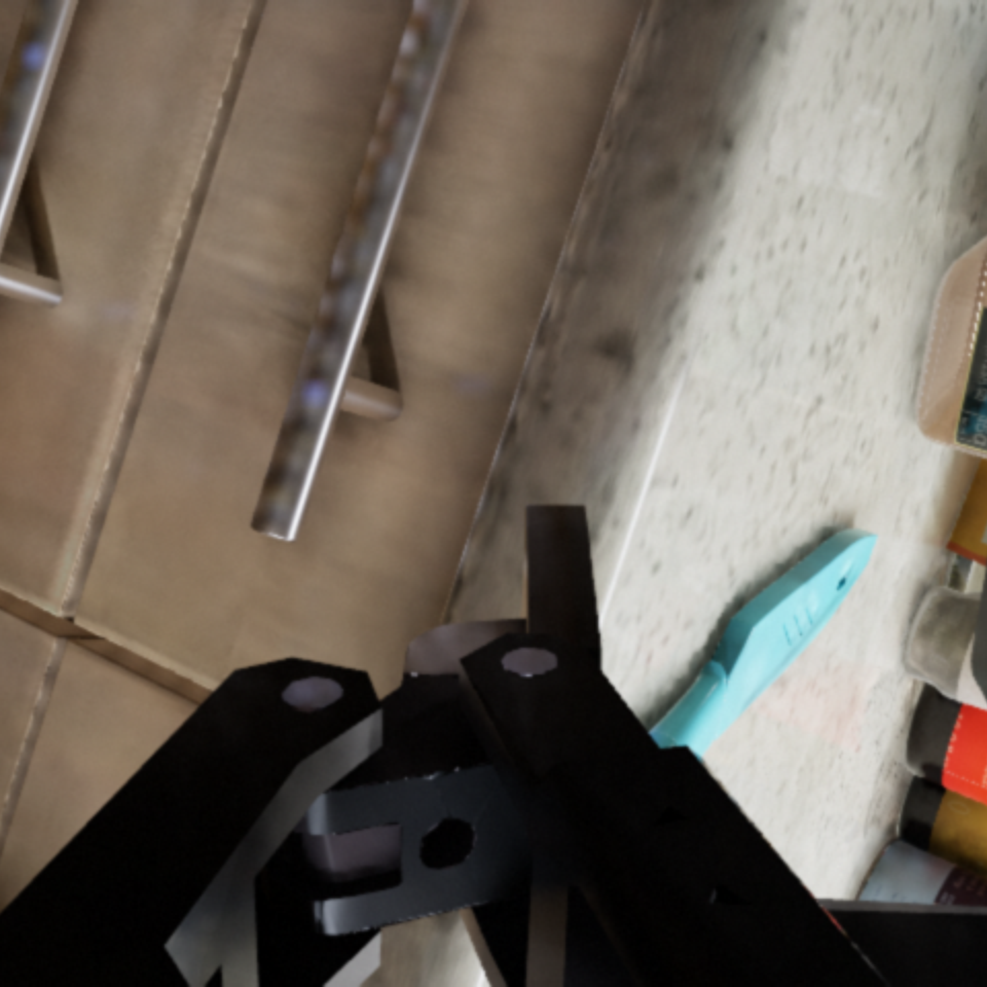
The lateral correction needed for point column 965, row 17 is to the right.
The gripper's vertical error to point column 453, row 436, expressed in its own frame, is 4.4 cm down.
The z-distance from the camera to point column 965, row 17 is 38.2 cm.
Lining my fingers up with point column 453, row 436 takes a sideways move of 5.0 cm to the left.
